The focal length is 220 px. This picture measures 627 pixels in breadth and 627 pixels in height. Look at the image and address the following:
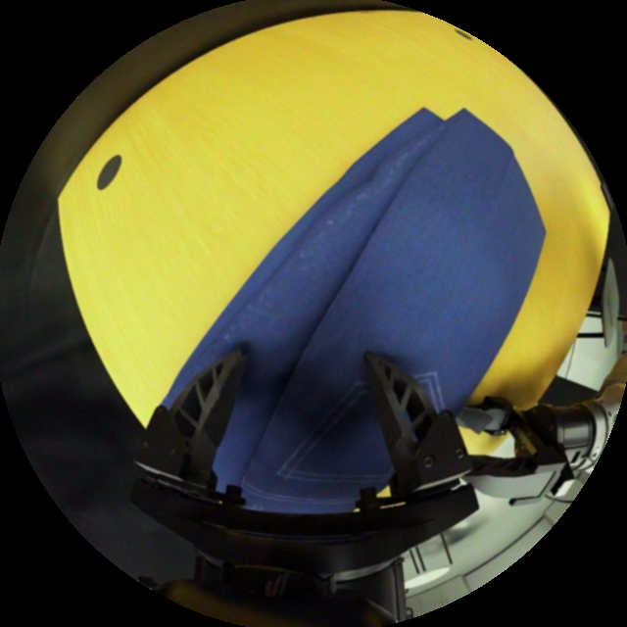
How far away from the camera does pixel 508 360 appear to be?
0.183 m

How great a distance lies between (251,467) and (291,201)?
23.0cm

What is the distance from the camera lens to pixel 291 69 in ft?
0.522

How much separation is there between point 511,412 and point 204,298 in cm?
34.5

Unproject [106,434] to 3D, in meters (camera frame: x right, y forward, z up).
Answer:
(-0.539, 0.329, -0.314)

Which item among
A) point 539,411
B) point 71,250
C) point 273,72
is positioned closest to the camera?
point 539,411

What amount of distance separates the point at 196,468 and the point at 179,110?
375 mm

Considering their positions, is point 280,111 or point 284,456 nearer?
point 284,456

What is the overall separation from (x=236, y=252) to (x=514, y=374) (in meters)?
0.339

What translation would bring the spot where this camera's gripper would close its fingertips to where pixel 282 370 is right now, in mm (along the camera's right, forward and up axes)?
(-16, 15, -14)

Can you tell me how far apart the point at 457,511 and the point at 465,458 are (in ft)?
0.078

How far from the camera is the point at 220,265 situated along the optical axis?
18.0cm

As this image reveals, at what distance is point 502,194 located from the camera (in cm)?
12.6

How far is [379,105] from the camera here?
164 mm

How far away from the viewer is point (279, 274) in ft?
0.508

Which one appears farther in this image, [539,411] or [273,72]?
[273,72]

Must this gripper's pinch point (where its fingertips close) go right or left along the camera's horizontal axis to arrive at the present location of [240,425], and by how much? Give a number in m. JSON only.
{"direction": "left", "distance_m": 0.054}

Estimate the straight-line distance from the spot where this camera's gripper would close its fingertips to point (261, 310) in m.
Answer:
0.046

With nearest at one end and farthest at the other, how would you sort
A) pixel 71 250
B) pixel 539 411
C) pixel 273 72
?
pixel 539 411
pixel 273 72
pixel 71 250

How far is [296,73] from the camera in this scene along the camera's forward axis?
0.160m

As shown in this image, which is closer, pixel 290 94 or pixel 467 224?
pixel 467 224

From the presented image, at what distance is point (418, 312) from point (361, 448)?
0.114 meters

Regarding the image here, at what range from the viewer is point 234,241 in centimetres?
17.8

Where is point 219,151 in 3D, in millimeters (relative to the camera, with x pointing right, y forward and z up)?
(-97, 171, 168)

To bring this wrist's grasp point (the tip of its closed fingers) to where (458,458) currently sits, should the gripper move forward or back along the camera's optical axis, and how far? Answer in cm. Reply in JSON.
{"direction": "back", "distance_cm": 8.1}

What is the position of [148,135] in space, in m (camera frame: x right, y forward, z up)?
(-0.223, 0.168, 0.240)

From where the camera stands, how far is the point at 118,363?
0.623ft
